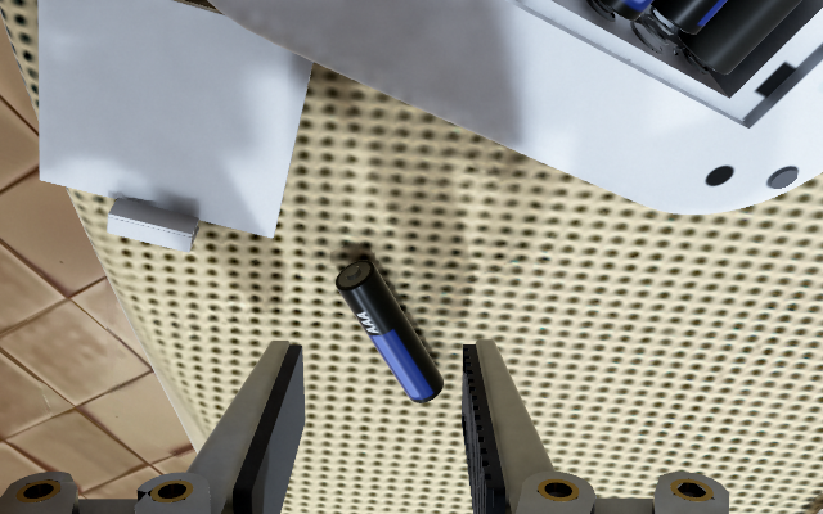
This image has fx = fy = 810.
The black blue battery @ (392, 324) is approximately 11 millimeters in width.
